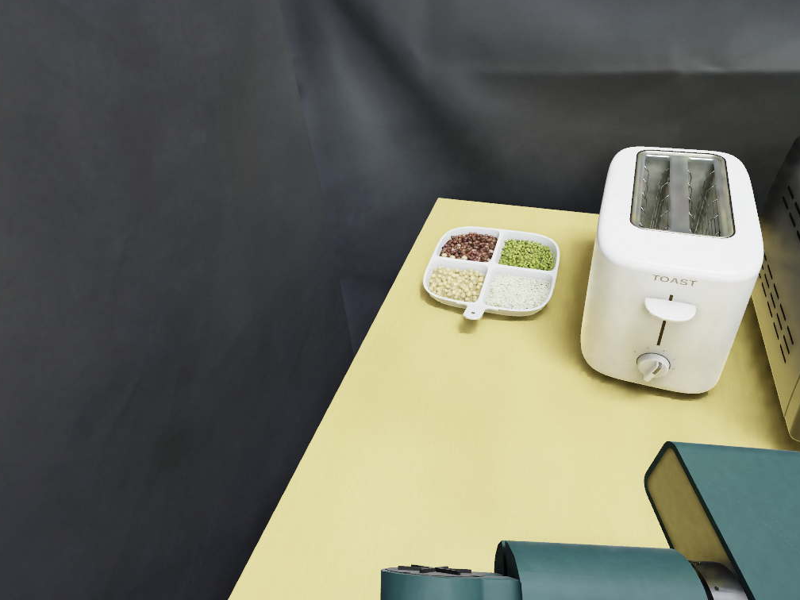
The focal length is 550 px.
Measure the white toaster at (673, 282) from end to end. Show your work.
Physical size ~ 26.3 cm
Edge pixels: (656, 387), (695, 150)
Apparent size = sqrt((695 - 656)**2 + (387 - 150)**2) = 240 px
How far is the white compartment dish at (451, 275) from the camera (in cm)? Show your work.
Physical size ~ 16.2 cm
Edge pixels: (427, 268), (555, 281)
Apparent size = sqrt((555 - 427)**2 + (281 - 268)**2) = 129 px
Distance = focal length * physical size / apparent size = 550 * 16.2 / 129 = 69.1 cm
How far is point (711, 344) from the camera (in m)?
0.50
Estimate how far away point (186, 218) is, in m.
0.69
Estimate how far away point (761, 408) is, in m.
0.53
